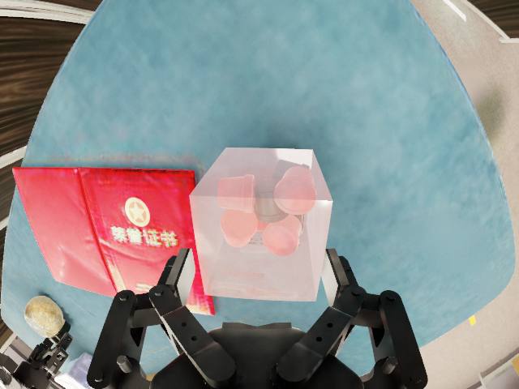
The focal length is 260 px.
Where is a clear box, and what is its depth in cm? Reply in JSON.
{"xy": [234, 211], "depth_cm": 15.1}
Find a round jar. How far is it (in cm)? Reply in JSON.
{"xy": [35, 312], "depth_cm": 35.7}
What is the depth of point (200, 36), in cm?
20.4
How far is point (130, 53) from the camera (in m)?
0.212
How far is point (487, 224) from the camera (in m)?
0.256
